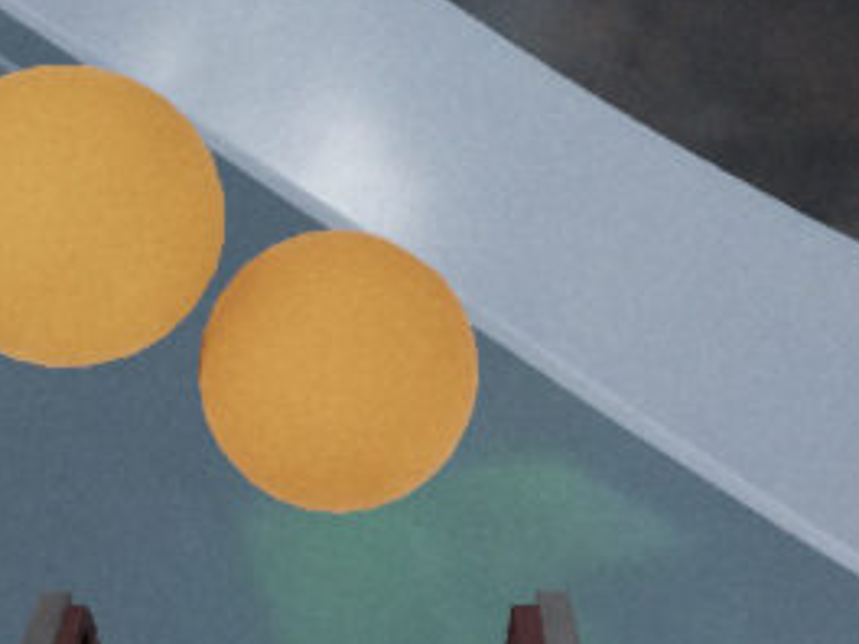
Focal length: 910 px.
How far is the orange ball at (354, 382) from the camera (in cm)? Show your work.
Actual size ≈ 3.8 cm
Edge pixels: (218, 297), (455, 445)
Apparent size = √((455 - 218)² + (445 - 297)²) = 279 px
Distance from the camera = focal length × actual size / apparent size = 910 × 3.8 / 279 = 12.4 cm
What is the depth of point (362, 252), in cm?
12.2
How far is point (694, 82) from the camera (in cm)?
17.6
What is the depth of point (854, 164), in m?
0.184
